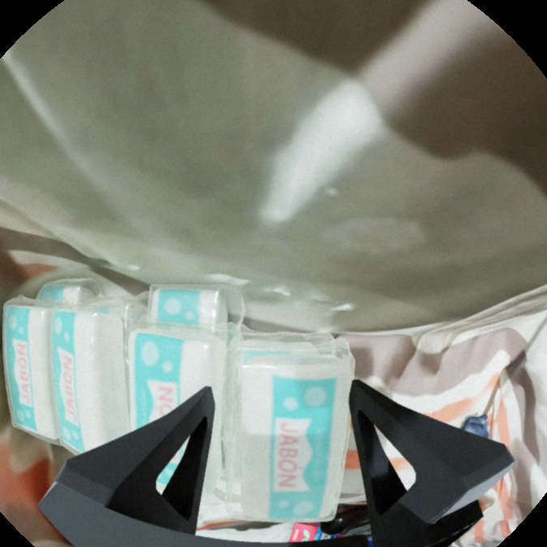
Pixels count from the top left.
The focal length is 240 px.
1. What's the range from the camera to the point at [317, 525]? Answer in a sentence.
The point at [317, 525] sits 215 mm from the camera.
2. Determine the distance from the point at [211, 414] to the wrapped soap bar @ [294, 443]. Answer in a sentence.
The direct distance between the point at [211, 414] and the wrapped soap bar @ [294, 443] works out to 43 mm.
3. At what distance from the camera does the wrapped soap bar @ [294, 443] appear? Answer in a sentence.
As far as I can tell, the wrapped soap bar @ [294, 443] is 96 mm from the camera.
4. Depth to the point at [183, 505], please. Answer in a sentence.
In camera coordinates, the point at [183, 505] has a depth of 57 mm.
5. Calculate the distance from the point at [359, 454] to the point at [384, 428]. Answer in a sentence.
The 3D distance between the point at [359, 454] and the point at [384, 428] comes to 30 mm.
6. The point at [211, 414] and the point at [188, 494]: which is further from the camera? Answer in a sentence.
Of the point at [211, 414] and the point at [188, 494], the one farther from the camera is the point at [211, 414].
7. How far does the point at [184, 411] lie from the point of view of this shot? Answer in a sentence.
Looking through the camera, the point at [184, 411] is about 72 mm away.
